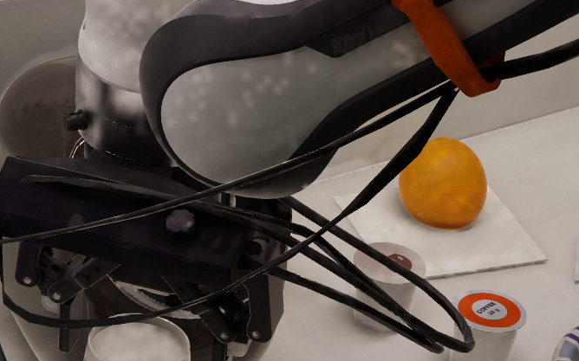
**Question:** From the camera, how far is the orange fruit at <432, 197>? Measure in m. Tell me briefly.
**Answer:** Maybe 1.634 metres.

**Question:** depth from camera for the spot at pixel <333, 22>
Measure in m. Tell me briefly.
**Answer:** 0.988 metres, roughly.

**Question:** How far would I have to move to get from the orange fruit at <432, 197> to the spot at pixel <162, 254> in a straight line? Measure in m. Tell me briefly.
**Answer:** approx 0.538 metres

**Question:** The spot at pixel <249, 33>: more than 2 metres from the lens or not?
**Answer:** no

